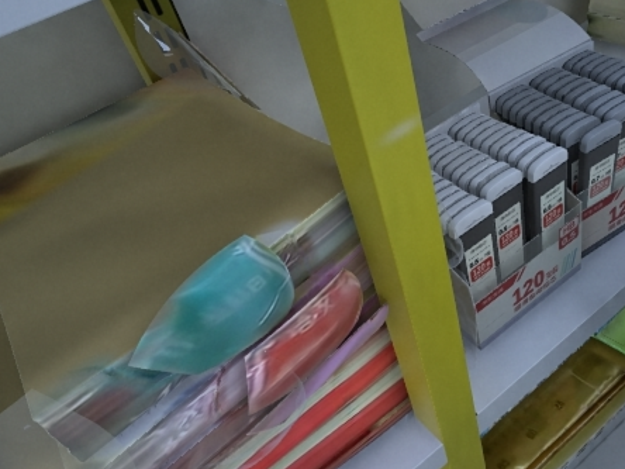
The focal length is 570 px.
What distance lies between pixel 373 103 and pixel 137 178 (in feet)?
0.63

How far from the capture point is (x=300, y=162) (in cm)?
30.0

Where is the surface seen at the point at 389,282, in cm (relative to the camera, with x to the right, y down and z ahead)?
(3.9, 2.3, 27.5)

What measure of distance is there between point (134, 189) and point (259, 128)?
0.257 ft

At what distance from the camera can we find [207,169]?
13.15 inches

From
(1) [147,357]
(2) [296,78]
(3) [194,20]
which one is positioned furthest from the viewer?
(2) [296,78]

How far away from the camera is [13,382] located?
1.197ft

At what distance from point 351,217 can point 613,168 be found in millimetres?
234

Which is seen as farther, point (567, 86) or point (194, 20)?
point (194, 20)

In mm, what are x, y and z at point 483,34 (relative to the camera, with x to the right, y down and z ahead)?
(145, -166, 468)

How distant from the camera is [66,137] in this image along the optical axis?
1.395 feet

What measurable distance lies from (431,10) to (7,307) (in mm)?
384

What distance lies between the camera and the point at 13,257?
0.34 metres

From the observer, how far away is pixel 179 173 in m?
0.34

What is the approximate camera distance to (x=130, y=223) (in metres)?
0.32

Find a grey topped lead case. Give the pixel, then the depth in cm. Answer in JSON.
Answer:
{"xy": [601, 154], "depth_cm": 37.4}

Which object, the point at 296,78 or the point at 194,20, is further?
the point at 296,78

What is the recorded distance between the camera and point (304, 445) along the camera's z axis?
1.122 feet
